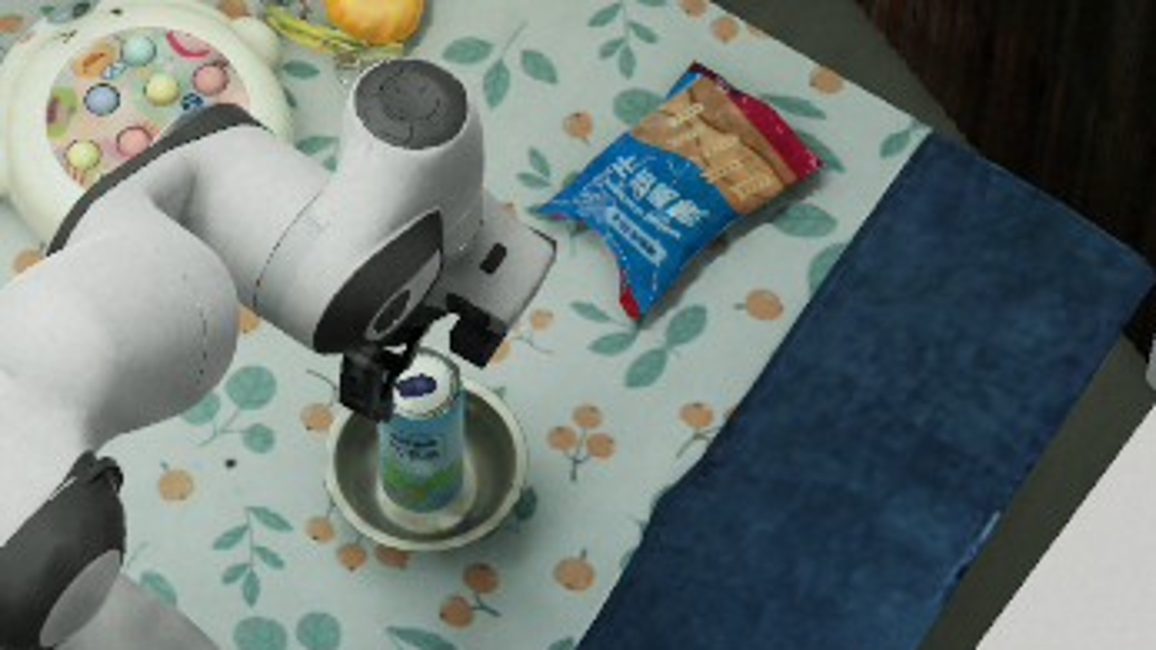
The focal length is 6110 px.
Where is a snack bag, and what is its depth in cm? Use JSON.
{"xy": [661, 211], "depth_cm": 417.0}
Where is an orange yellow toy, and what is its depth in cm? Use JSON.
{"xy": [378, 15], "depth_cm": 423.0}
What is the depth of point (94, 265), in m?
3.38
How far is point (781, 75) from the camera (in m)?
4.26
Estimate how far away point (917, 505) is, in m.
4.12
